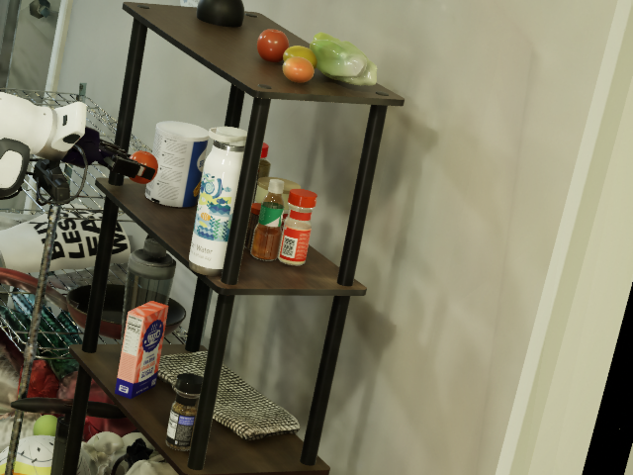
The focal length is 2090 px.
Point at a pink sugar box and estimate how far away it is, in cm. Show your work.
Location: (141, 348)
Opposite edges: (133, 397), (149, 301)
Size in the image = sqrt((149 - 133)^2 + (397 - 301)^2) = 97 px
True size ≈ 18.3 cm
Distance = focal length * true size / size in the image = 2090 * 18.3 / 97 = 394.3 cm
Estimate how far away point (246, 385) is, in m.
4.062
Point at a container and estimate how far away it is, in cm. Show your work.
Location: (190, 156)
Opposite edges: (169, 207), (181, 140)
Size in the image = sqrt((181 - 169)^2 + (207 - 140)^2) = 68 px
True size ≈ 13.3 cm
Distance = focal length * true size / size in the image = 2090 * 13.3 / 68 = 408.8 cm
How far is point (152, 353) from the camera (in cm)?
394.6
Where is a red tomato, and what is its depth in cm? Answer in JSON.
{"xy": [147, 158], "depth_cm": 379.7}
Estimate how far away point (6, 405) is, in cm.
475.5
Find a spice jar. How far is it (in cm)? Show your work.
Location: (294, 246)
Opposite edges: (291, 265), (304, 189)
Size in the image = sqrt((304 - 291)^2 + (265 - 189)^2) = 77 px
True size ≈ 13.7 cm
Distance = focal length * true size / size in the image = 2090 * 13.7 / 77 = 371.9 cm
